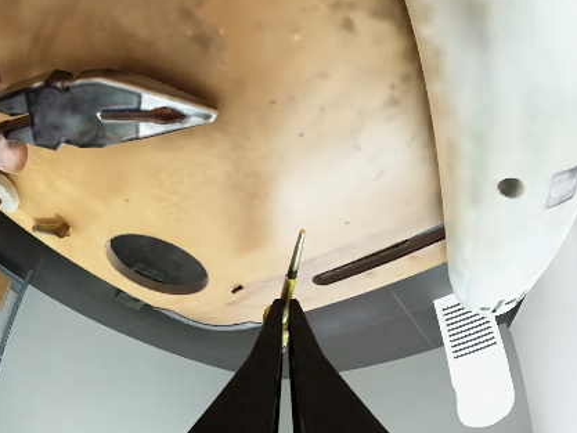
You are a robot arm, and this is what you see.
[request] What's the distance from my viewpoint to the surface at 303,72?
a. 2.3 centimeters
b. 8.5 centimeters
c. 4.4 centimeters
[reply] b
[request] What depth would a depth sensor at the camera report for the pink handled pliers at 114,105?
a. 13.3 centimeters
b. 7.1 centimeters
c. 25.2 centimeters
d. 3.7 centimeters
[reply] b
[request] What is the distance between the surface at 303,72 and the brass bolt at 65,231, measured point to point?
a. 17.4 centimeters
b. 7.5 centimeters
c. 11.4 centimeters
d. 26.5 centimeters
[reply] a
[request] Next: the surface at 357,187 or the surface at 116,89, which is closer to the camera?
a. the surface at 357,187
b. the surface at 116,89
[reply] b
